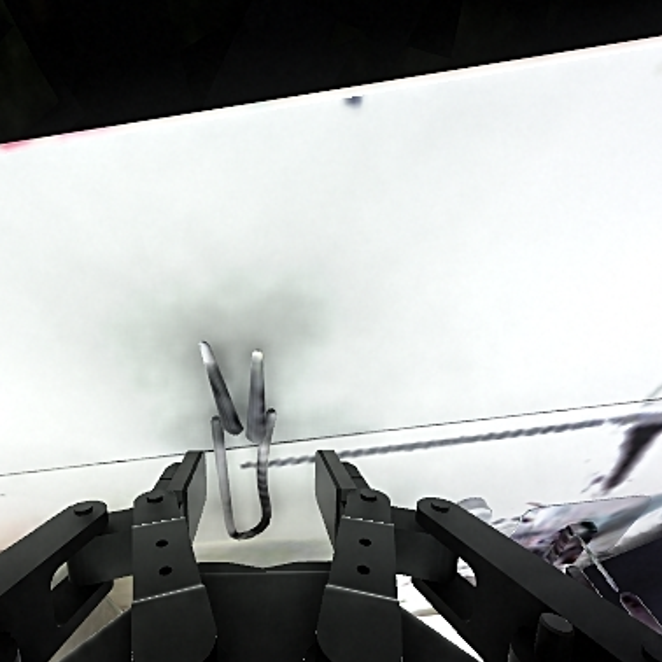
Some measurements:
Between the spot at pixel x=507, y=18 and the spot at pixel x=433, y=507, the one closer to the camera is the spot at pixel x=433, y=507.
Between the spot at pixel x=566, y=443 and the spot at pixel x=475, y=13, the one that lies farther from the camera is the spot at pixel x=475, y=13.
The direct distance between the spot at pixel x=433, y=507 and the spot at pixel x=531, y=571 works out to 2.6 centimeters.
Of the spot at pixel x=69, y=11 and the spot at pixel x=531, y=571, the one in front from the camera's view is the spot at pixel x=531, y=571.
